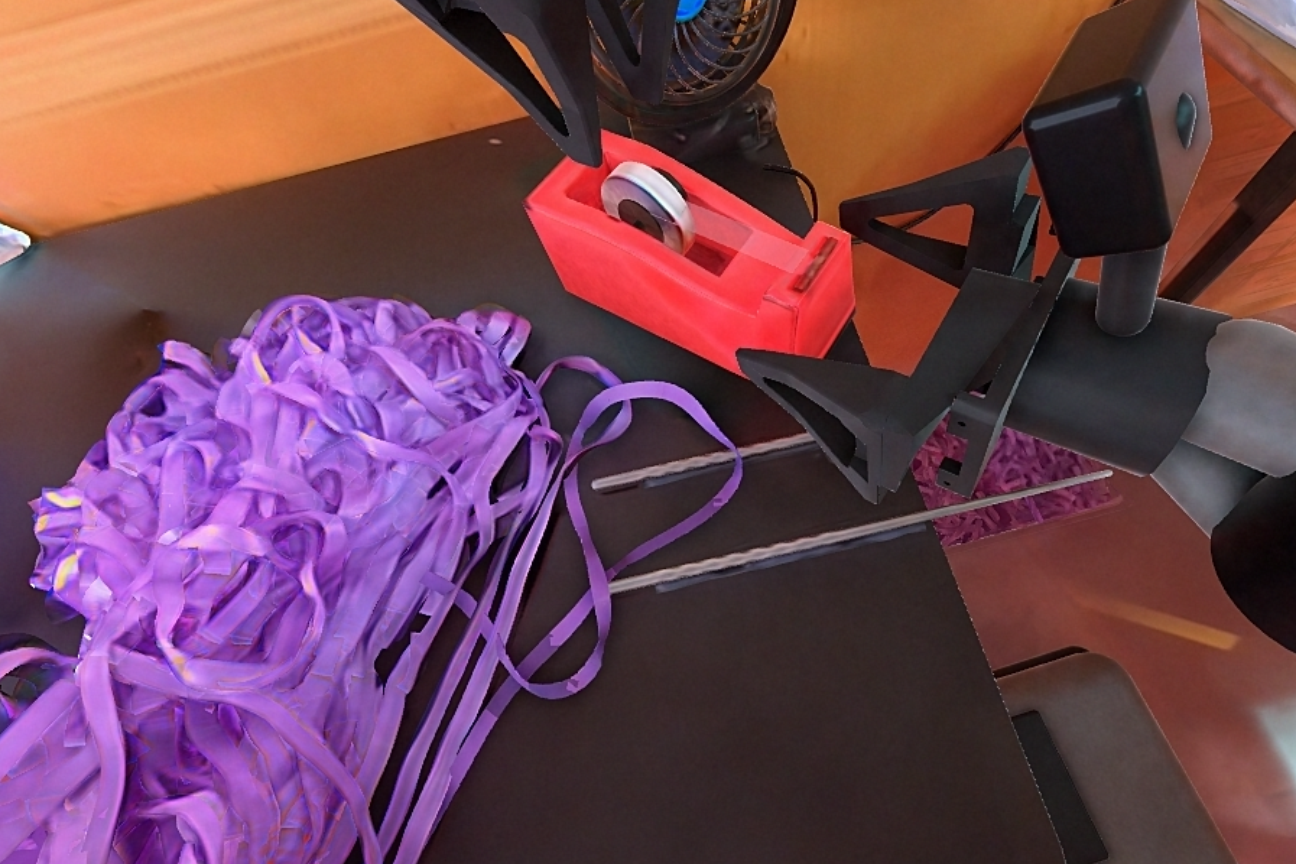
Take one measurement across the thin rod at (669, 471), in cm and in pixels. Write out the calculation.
Actual span ≈ 6.9 cm
Edge pixels: (593, 489), (736, 457)
Apparent span = √((736 − 593)² + (489 − 457)²) = 147 px
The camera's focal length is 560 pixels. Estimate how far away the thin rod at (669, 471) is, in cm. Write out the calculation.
Distance from the camera = focal length × actual span / apparent span = 560 × 6.9 / 147 = 26.3 cm
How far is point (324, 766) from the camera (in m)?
0.200
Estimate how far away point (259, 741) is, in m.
0.198
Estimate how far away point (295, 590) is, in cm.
22.7
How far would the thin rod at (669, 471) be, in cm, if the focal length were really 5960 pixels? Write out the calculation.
Distance from the camera = focal length × actual span / apparent span = 5960 × 6.9 / 147 = 279.8 cm
